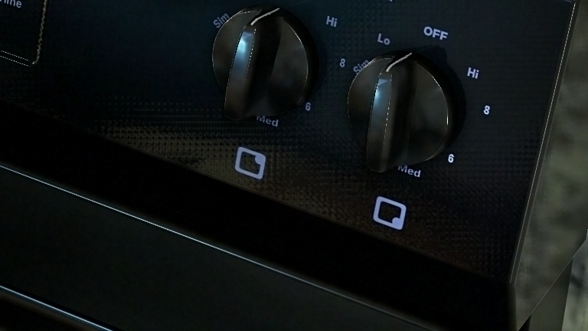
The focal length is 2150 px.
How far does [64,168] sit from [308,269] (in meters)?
0.13

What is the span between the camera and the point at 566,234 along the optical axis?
1.02 meters

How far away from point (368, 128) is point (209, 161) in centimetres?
10.7

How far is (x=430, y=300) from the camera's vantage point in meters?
1.00

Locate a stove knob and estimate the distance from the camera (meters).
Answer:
[281,65], 0.971 meters

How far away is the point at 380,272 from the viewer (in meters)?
1.01

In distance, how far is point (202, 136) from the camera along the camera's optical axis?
3.333 feet

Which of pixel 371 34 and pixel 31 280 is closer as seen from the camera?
pixel 371 34

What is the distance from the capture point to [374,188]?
0.98 metres

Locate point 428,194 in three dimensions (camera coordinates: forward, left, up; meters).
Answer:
(0.969, -0.061, -0.013)

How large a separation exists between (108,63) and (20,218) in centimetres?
14.2

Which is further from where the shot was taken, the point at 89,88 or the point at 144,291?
the point at 144,291

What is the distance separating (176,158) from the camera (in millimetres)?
1026

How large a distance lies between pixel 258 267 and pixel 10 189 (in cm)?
15.0

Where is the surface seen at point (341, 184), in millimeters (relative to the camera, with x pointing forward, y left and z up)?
(988, -22, -9)

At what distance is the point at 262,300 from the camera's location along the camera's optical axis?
107.8 cm

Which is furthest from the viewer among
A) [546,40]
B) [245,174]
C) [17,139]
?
[17,139]

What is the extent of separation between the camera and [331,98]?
0.98 metres
